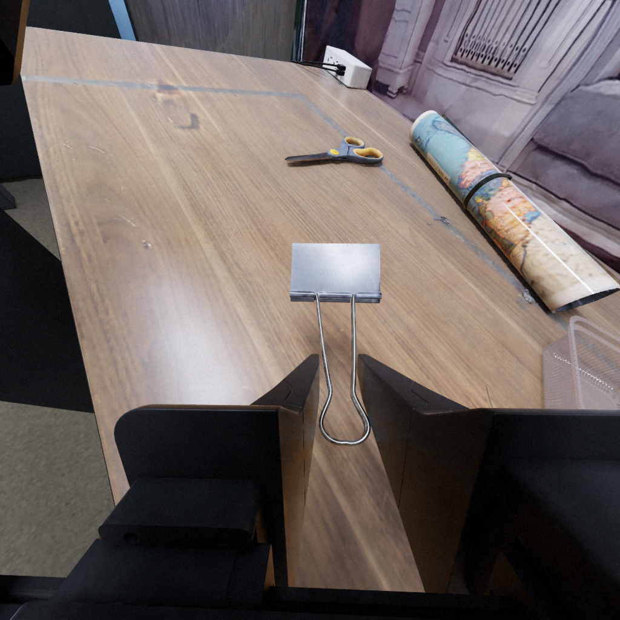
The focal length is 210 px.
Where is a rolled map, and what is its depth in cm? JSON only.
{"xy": [490, 206], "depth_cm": 33.3}
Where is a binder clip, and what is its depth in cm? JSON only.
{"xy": [328, 280], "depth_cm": 12.1}
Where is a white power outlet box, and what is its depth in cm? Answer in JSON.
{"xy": [356, 77], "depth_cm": 59.2}
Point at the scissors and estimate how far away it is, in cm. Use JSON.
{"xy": [345, 150], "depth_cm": 37.6}
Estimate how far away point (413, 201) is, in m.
0.364
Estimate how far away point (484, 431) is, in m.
0.035
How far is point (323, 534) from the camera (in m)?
0.133
